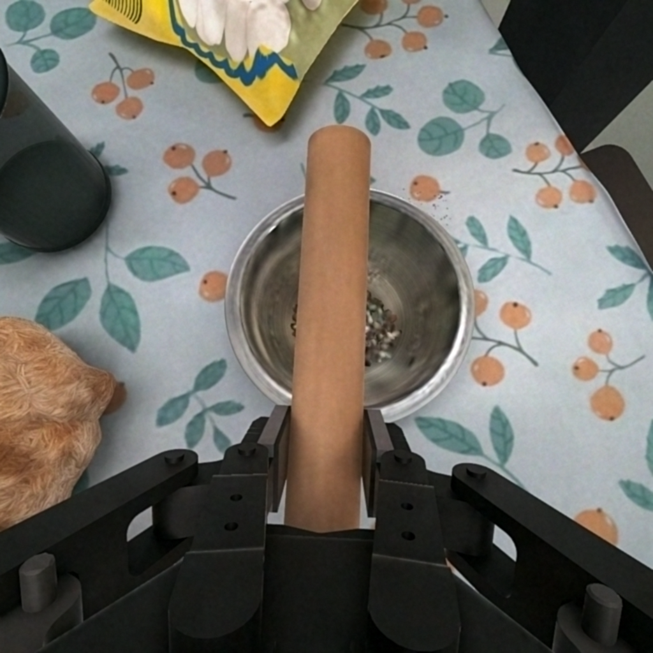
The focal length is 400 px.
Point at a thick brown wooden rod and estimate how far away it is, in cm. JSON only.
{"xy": [333, 315], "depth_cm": 14.3}
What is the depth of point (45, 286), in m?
0.28
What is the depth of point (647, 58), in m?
0.44
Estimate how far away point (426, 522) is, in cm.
7.5
